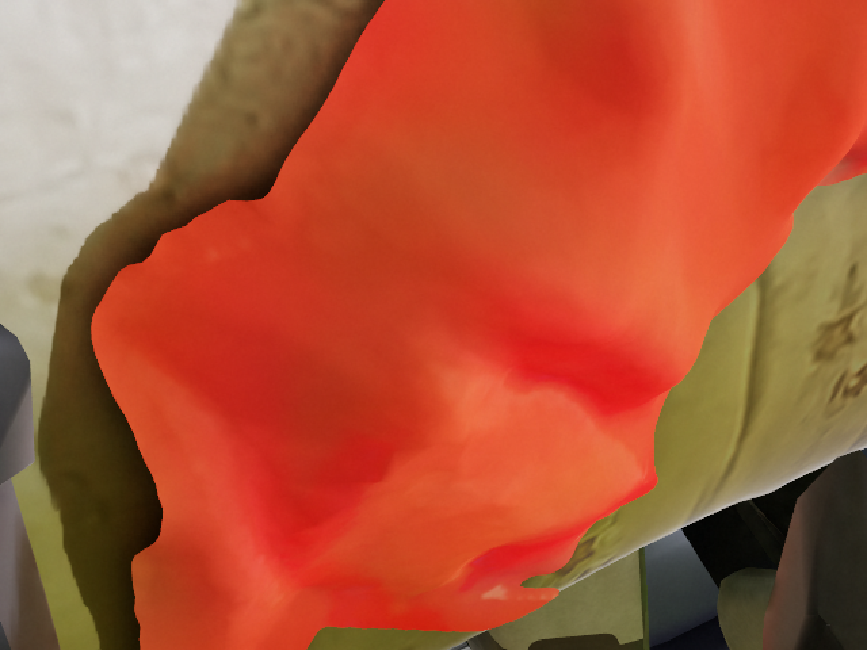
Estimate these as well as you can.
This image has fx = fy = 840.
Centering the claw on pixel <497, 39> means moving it 1.1 cm to the right and 3.0 cm up.
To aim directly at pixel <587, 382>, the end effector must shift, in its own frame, down.
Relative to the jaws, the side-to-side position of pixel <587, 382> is 3.2 cm to the right.
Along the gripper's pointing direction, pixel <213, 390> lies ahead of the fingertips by 5.5 cm.
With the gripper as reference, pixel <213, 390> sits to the left.
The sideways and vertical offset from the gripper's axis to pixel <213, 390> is 3.8 cm to the left and 2.5 cm down.
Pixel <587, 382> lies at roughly 17.3 cm from the camera.
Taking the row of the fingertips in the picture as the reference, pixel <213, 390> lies above it.
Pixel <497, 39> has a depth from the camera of 13.6 cm.
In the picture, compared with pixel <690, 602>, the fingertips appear higher.
